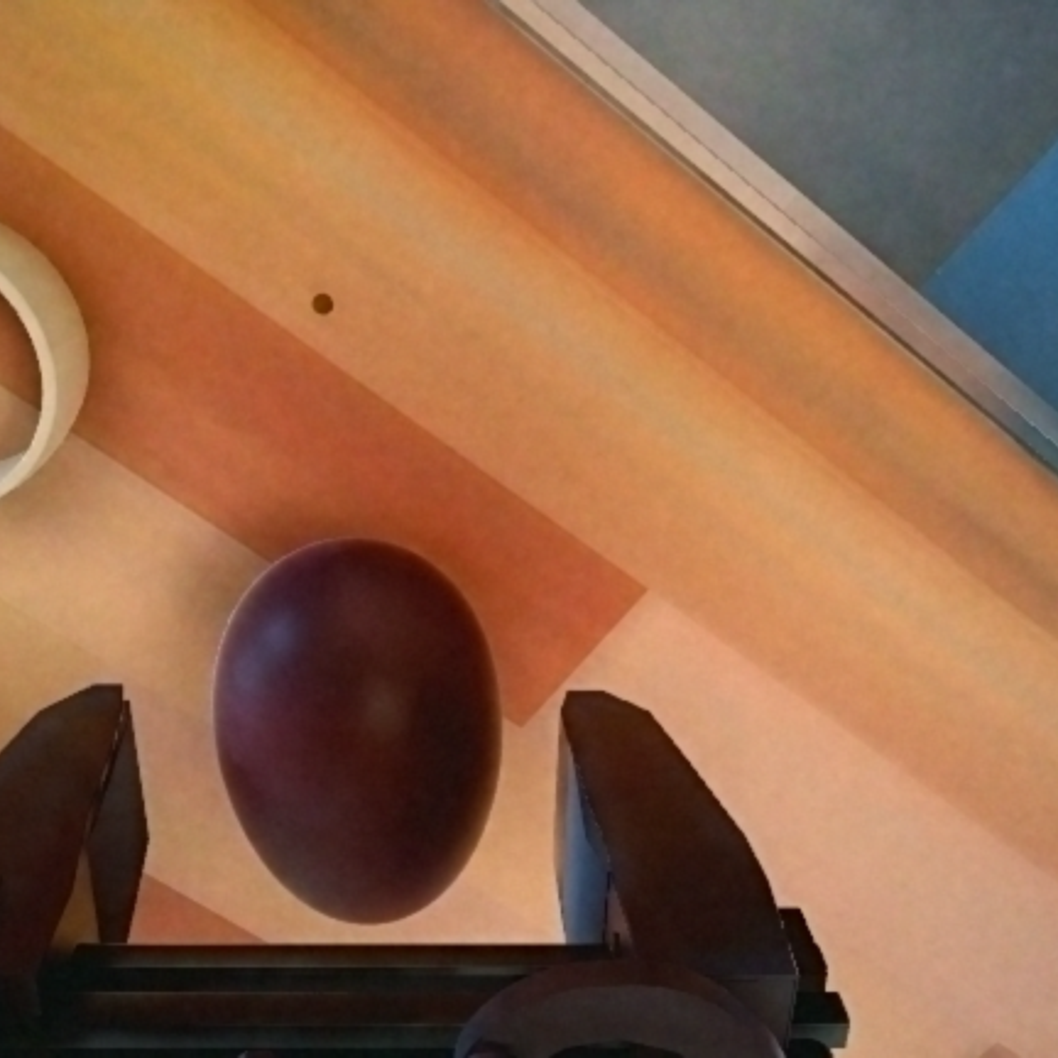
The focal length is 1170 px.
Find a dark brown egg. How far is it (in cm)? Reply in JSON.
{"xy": [415, 701], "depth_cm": 14.0}
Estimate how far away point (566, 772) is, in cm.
13.7
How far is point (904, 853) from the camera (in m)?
0.193
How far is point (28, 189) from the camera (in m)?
0.152
